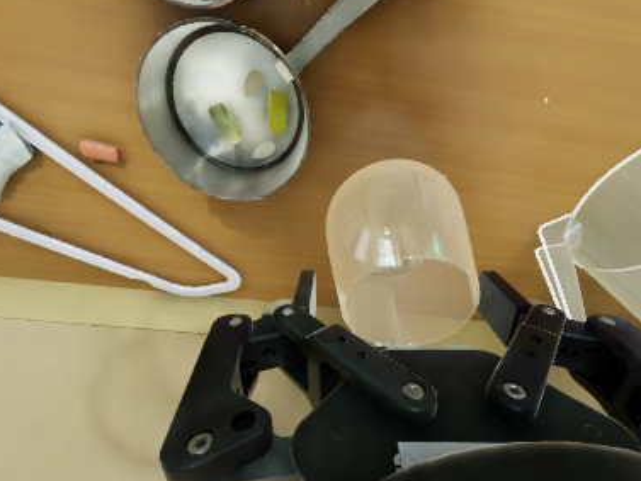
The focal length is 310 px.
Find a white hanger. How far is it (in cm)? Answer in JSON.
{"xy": [162, 226], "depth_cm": 24.2}
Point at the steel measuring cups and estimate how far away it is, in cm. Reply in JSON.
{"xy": [169, 99], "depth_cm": 17.8}
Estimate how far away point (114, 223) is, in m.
0.249
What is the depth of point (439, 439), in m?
0.071
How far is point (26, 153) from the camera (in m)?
0.202
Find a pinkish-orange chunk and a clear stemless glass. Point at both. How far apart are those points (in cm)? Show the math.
Pinkish-orange chunk: at (94, 150), depth ≈ 20.1 cm
Clear stemless glass: at (376, 221), depth ≈ 15.0 cm
Offset in the image plane ≈ 18.8 cm
Depth offset = 20.1 − 15.0 = 5.1 cm
Distance = √(offset in the image plane² + depth offset²) = √(18.8² + 5.1²) = 19.5 cm
